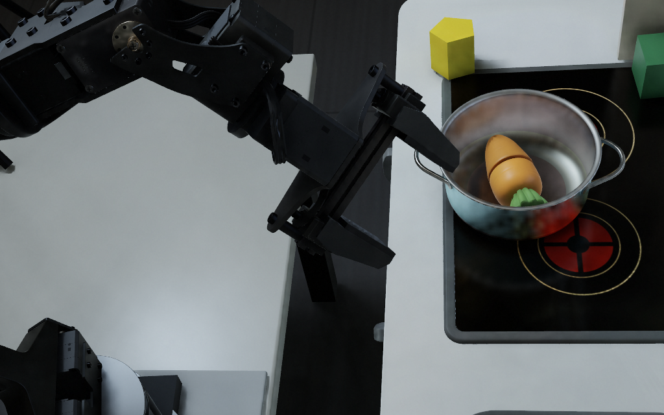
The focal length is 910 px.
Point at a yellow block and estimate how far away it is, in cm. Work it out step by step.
Position in the image: (447, 32)
Edge pixels: (450, 17), (453, 78)
Apparent size = sqrt((453 - 450)^2 + (78 - 17)^2) = 61 px
True size ≈ 5.4 cm
Distance = focal length * true size / apparent size = 910 * 5.4 / 61 = 80.6 cm
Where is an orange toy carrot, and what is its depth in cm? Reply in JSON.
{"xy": [508, 150], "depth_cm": 70.4}
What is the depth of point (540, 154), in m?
0.74
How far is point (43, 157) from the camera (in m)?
1.00
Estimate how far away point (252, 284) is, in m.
0.86
